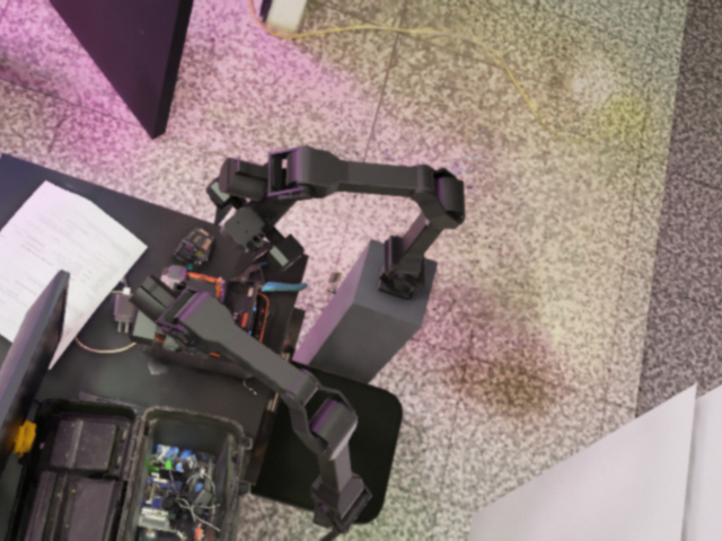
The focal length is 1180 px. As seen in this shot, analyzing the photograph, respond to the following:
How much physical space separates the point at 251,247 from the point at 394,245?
0.34m

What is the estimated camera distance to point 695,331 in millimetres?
3384

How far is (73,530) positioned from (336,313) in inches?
29.52

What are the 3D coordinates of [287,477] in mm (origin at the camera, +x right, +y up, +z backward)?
(-151, -422, -2414)

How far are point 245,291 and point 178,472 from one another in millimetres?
333

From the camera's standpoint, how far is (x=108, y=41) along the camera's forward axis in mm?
3016

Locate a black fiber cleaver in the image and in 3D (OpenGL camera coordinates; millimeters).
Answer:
(188,251), at (-307, 33, -2110)

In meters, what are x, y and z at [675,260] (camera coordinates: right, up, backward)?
(0.918, 0.028, -3.461)

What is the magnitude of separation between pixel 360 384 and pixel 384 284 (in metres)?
0.36

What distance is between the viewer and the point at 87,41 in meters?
3.14

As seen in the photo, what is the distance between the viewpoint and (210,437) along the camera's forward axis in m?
2.01

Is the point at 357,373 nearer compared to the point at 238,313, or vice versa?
the point at 238,313

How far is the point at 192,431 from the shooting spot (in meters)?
1.99

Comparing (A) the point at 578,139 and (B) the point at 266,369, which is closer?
(B) the point at 266,369

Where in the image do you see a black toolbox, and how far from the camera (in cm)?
(85, 500), 190.6 cm

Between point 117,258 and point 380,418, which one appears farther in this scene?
point 380,418

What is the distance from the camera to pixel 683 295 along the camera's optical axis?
3421 mm

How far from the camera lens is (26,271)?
6.796 ft

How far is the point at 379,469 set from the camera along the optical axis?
97.32 inches
